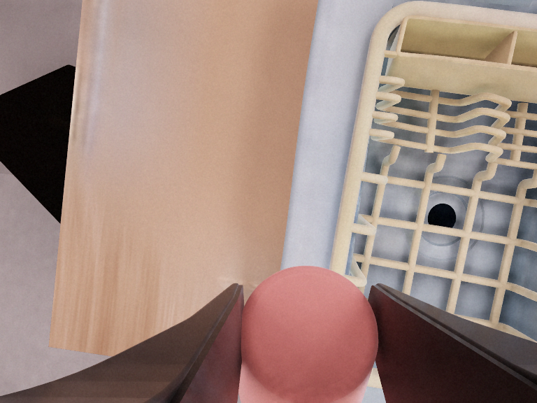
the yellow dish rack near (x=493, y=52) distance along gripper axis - 6 inches.
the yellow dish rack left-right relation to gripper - Right.
